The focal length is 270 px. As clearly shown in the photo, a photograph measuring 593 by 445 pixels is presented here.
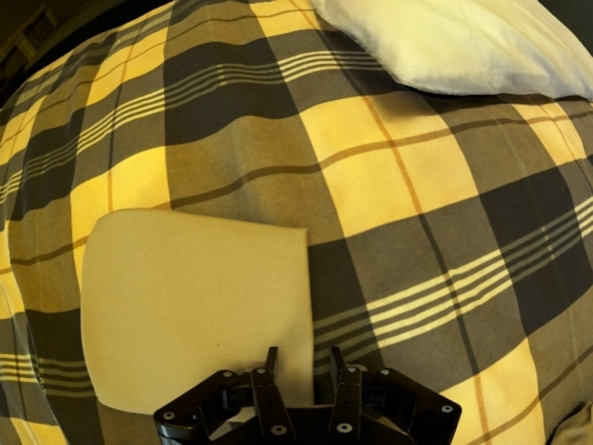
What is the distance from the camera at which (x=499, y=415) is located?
15.3 centimetres

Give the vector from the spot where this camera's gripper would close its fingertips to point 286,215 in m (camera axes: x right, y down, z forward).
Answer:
(-0.014, -0.106, 0.045)

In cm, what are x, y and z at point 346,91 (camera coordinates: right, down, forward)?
(5.8, -15.1, 27.8)

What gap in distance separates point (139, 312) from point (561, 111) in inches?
25.03

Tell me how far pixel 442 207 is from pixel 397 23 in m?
0.21

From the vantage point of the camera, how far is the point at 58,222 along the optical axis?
24.0 cm

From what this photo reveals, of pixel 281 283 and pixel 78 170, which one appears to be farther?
pixel 78 170

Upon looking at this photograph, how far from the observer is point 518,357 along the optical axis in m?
0.17

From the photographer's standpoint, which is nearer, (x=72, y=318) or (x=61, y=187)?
(x=72, y=318)

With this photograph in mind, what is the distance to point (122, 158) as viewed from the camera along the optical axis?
0.810ft

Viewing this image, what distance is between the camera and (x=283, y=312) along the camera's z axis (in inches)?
7.29

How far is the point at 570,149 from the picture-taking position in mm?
238

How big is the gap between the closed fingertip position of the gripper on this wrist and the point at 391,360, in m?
0.08

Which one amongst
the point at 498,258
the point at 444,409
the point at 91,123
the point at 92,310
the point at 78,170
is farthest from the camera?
the point at 91,123

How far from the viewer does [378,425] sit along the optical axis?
85 mm

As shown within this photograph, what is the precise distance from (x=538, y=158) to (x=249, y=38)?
427 mm

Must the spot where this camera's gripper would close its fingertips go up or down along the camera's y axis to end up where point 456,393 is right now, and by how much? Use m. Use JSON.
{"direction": "down", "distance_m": 0.051}

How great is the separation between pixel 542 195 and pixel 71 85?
29.69 inches

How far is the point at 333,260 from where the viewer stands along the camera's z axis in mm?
224

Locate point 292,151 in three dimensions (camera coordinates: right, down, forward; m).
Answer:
(-0.004, -0.070, 0.256)

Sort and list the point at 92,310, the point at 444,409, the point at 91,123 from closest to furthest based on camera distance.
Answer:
1. the point at 444,409
2. the point at 92,310
3. the point at 91,123

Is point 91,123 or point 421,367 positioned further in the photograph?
point 91,123

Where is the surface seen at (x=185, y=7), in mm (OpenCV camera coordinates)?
(-218, -422, 371)

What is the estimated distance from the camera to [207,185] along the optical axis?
24.3 cm

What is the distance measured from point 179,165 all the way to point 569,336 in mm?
475

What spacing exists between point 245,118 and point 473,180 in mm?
248

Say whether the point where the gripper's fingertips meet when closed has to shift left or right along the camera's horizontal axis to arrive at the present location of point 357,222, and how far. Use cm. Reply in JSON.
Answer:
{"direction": "right", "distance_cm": 4.8}
